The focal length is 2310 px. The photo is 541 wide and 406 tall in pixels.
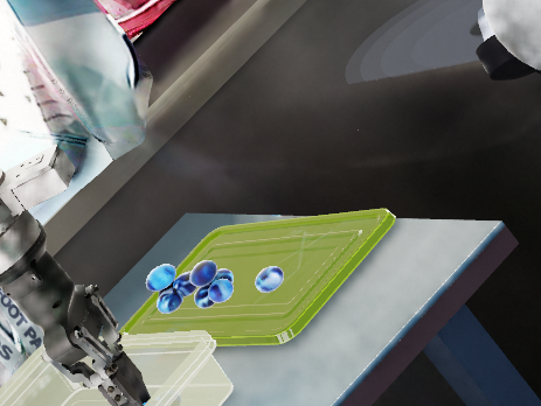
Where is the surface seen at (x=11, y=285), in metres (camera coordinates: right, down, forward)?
(-0.213, 0.068, 1.895)

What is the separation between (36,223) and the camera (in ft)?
6.232

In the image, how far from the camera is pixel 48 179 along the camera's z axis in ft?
6.085

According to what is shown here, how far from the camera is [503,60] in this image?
2.464 meters

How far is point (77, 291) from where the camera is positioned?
6.402 ft

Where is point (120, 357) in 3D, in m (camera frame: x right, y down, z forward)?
(-0.127, 0.131, 1.961)

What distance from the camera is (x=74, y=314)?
1.923 metres

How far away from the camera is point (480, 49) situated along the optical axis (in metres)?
2.485

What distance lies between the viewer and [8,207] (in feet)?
6.138

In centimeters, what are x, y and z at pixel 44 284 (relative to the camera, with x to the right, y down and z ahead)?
(-18.5, 6.7, 190.0)

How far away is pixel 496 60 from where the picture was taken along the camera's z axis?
8.104 feet

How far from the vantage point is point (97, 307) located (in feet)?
6.408
